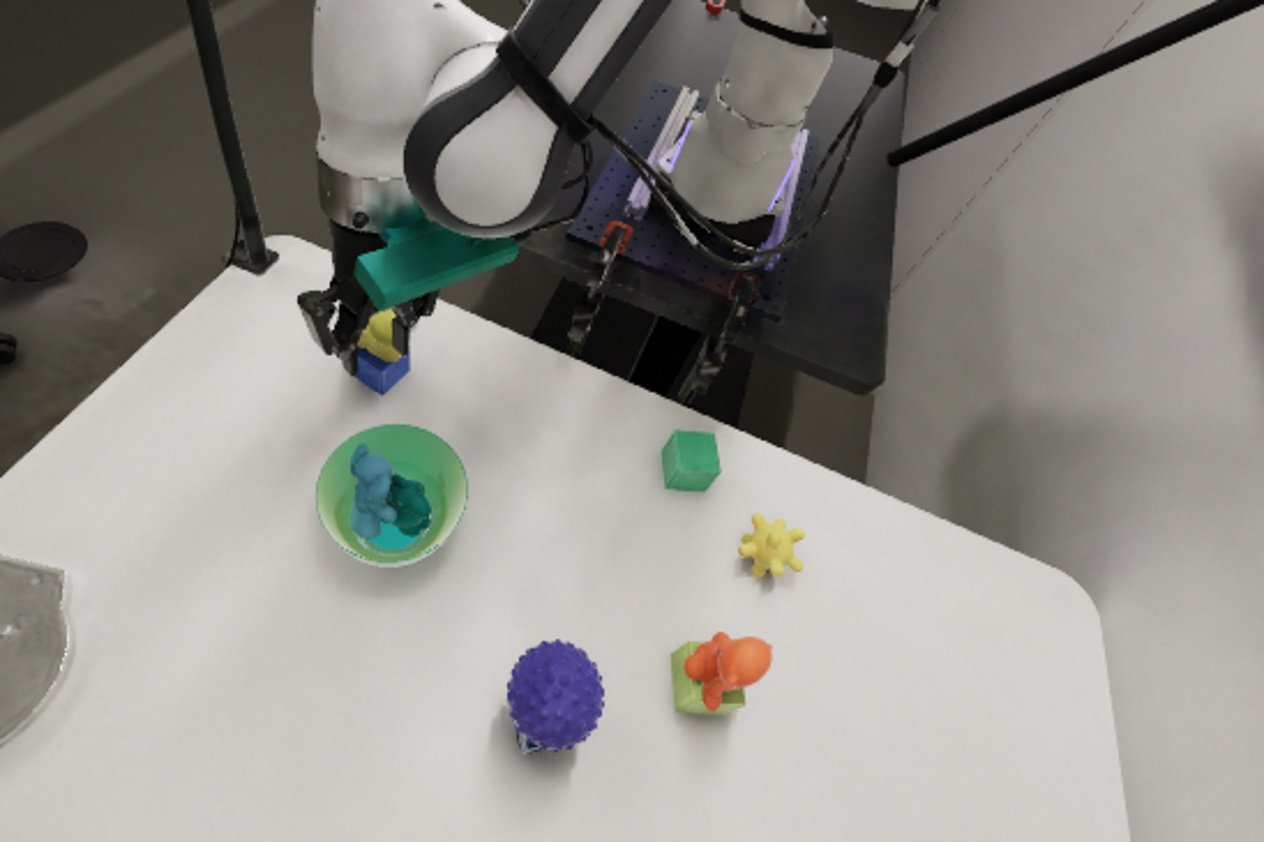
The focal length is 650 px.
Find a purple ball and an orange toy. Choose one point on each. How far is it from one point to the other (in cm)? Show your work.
Purple ball: pixel (559, 679), depth ≈ 53.7 cm
Orange toy: pixel (727, 667), depth ≈ 57.4 cm
Gap in the image plane ≈ 15.0 cm
Depth gap = 57.4 - 53.7 = 3.7 cm
Distance = √(gap in the image plane² + depth gap²) = √(15.0² + 3.7²) = 15.4 cm
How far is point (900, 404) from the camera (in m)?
1.60
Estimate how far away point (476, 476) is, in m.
0.78
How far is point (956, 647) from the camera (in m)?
0.75
